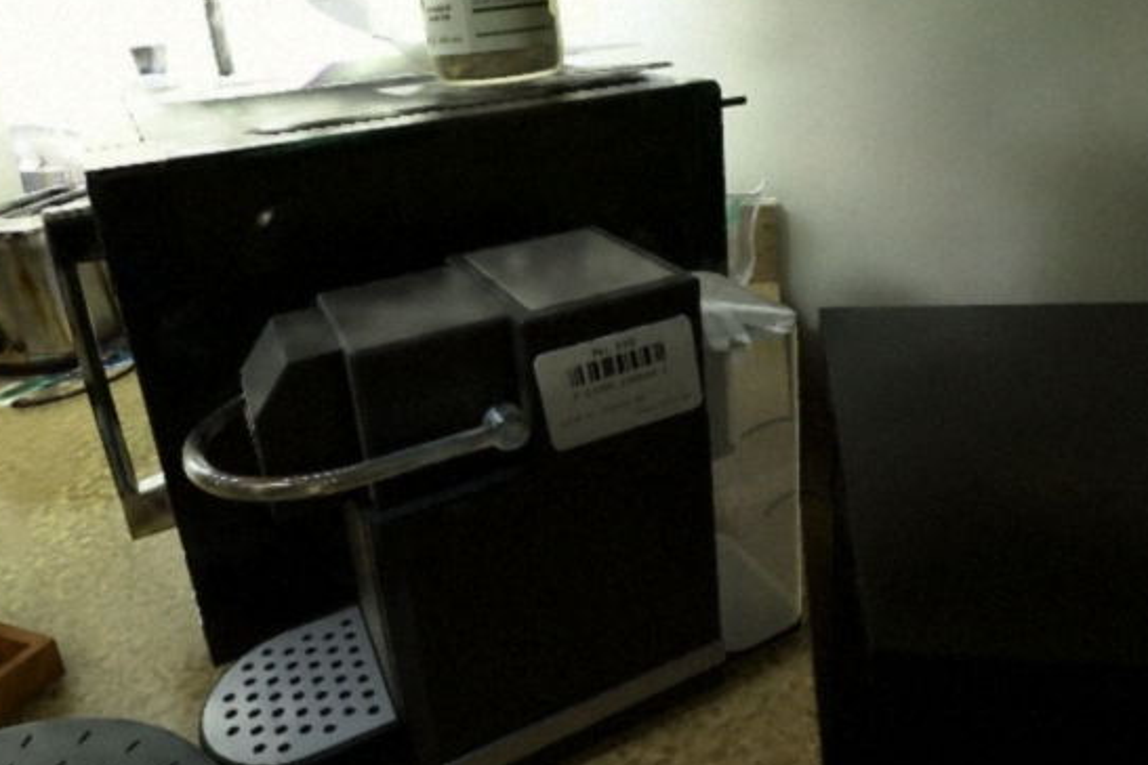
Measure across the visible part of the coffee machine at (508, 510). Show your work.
Real span ≈ 24.9 cm
Edges: (395, 278), (618, 734)
Apparent span = √((618 − 395)² + (734 − 278)²) = 508 px
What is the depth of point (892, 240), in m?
1.041
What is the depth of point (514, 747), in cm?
40.8
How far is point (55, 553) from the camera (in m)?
0.628
